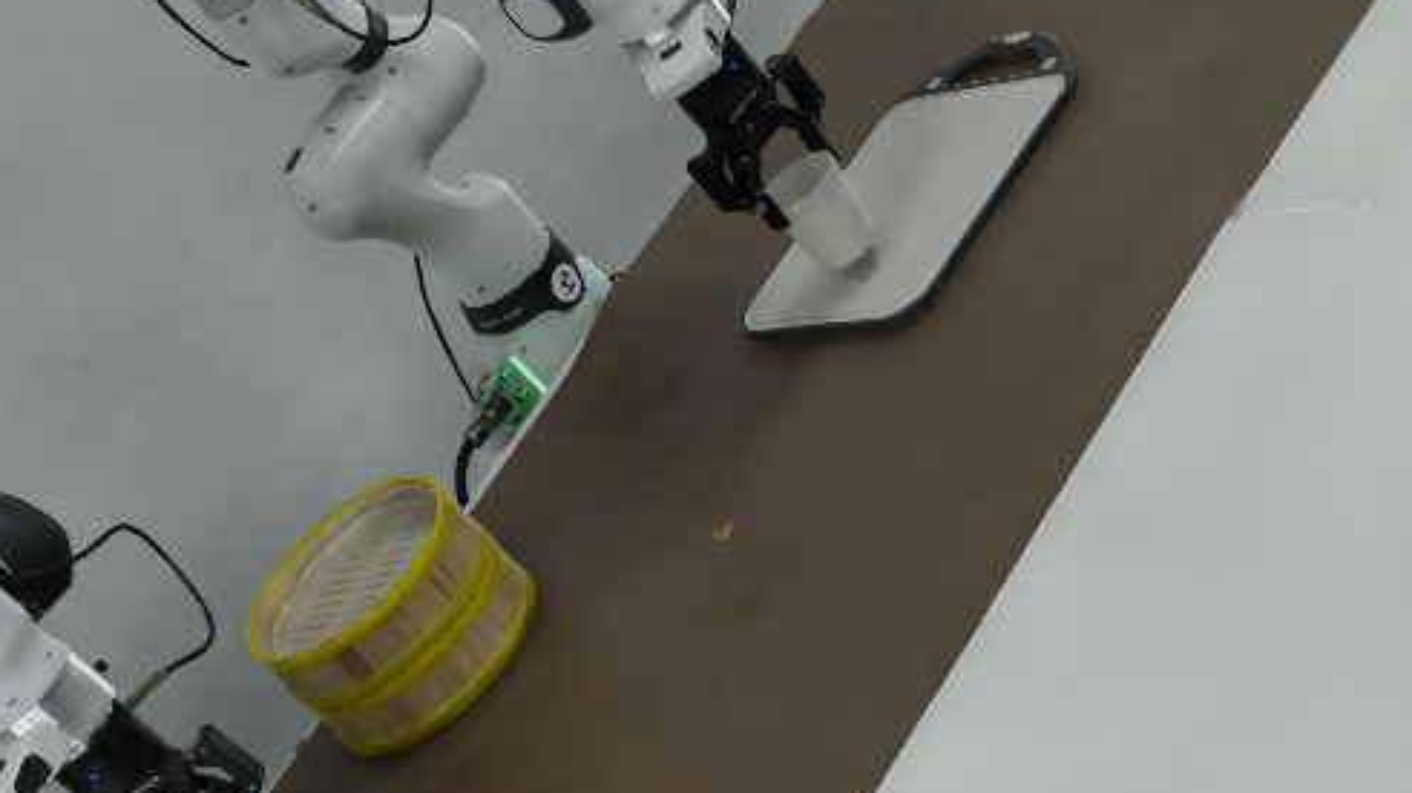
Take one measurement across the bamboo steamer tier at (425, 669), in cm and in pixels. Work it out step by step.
Physical size ≈ 21.8 cm
Opposite edges: (347, 746), (526, 571)
Size in the image = √((526 - 347)² + (746 - 571)²) = 250 px
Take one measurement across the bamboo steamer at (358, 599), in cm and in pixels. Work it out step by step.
Physical size ≈ 21.7 cm
Opposite edges: (278, 680), (456, 503)
Size in the image = √((456 - 278)² + (680 - 503)²) = 251 px
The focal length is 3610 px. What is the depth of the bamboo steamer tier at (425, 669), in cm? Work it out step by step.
Distance = focal length · physical size / size in the image = 3610 · 21.8 / 250 = 314.8 cm
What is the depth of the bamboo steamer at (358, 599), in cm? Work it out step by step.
Distance = focal length · physical size / size in the image = 3610 · 21.7 / 251 = 312.1 cm
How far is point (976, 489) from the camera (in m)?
2.84
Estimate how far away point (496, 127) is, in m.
4.14
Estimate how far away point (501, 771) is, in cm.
299.1
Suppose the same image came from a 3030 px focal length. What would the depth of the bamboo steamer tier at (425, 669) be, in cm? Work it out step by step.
Distance = focal length · physical size / size in the image = 3030 · 21.8 / 250 = 264.2 cm
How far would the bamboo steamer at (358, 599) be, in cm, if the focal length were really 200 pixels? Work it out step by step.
Distance = focal length · physical size / size in the image = 200 · 21.7 / 251 = 17.3 cm
